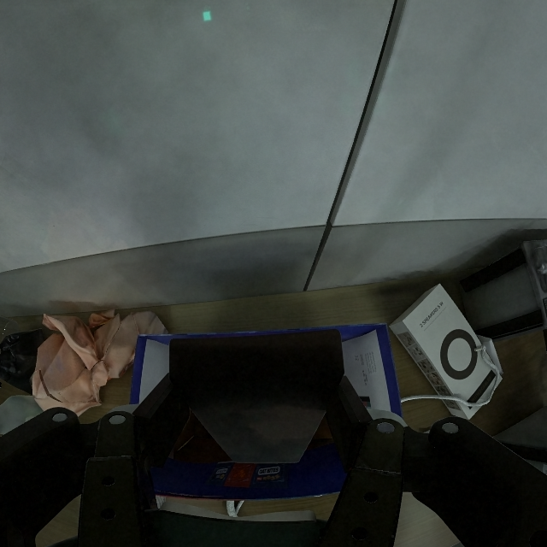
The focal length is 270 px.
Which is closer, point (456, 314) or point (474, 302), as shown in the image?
point (456, 314)

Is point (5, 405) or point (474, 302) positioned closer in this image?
point (5, 405)

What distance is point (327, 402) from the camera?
10.5 centimetres

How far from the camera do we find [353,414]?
0.07 meters

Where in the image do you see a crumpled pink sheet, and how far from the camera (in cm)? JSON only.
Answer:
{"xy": [79, 343], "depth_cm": 36.1}

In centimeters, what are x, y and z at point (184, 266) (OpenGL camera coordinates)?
(-11.1, 0.9, -33.0)

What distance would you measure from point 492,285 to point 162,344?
52.9 centimetres

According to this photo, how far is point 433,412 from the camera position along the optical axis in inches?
16.08

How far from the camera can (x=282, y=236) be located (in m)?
0.29

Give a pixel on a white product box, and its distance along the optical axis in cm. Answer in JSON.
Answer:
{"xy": [429, 323], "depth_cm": 40.9}

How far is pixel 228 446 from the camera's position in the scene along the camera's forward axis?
0.15 m

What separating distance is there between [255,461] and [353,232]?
0.25m

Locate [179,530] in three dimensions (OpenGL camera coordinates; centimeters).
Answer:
(-1.7, -4.6, -3.2)

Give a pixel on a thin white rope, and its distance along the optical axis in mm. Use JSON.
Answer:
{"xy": [439, 396], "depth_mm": 374}

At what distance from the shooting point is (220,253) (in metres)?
0.31

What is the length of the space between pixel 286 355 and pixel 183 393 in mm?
46

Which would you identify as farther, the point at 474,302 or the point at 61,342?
the point at 474,302

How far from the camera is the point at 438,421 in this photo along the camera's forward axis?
0.06 metres

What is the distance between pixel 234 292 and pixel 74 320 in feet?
0.97

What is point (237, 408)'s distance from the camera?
0.11 meters
